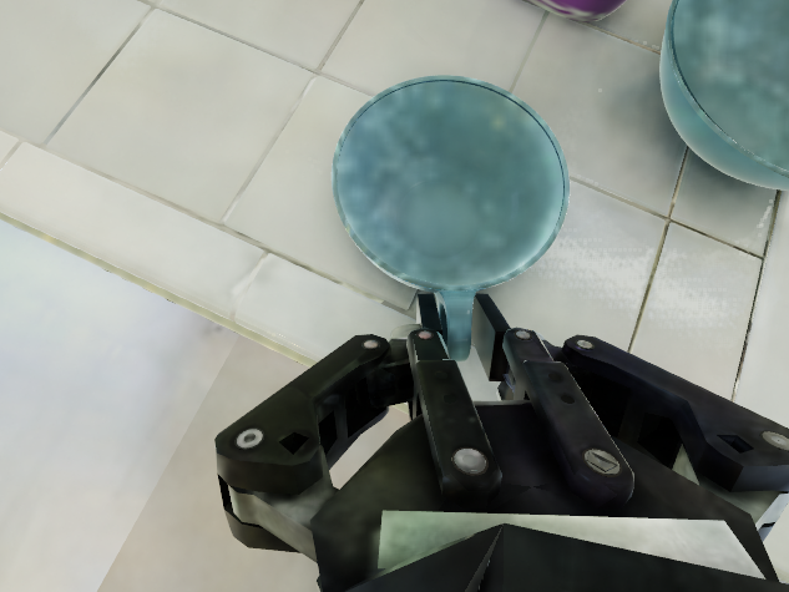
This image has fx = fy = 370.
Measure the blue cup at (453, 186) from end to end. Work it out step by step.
Actual size ≈ 10.3 cm
Edges: (375, 94), (524, 270)
Size in the image = √((524 - 375)² + (270 - 94)²) = 231 px
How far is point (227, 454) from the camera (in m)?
0.077
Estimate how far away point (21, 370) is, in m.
1.044
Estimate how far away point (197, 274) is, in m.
0.196
